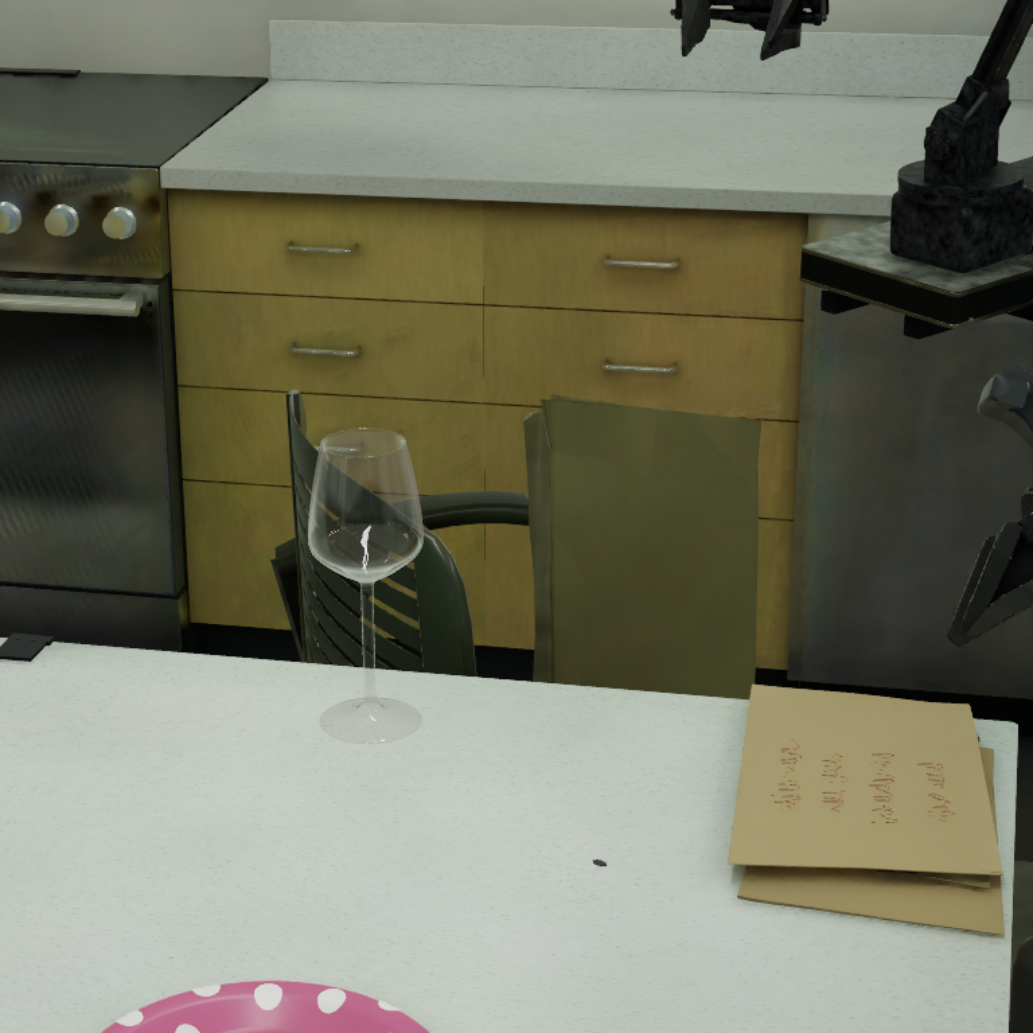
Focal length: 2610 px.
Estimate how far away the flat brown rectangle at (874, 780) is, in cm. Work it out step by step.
Physical size: about 16.9 cm
Endpoints: (739, 774), (985, 785)
Size in the image = sqrt((985 - 739)^2 + (785 - 774)^2) = 246 px
Distance = focal length * physical size / size in the image = 2610 * 16.9 / 246 = 179.3 cm
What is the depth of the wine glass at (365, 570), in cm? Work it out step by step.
Physical size: about 23.5 cm
Endpoints: (365, 427), (365, 743)
Size in the image = 743 - 427 = 316 px
Distance = focal length * physical size / size in the image = 2610 * 23.5 / 316 = 194.1 cm
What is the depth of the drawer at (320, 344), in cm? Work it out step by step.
Physical size: about 47.4 cm
Endpoints: (175, 338), (484, 352)
Size in the image = sqrt((484 - 175)^2 + (352 - 338)^2) = 309 px
Distance = focal length * physical size / size in the image = 2610 * 47.4 / 309 = 400.4 cm
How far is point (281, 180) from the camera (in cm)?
377.2
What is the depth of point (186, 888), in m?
1.737
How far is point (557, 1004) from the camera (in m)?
1.594
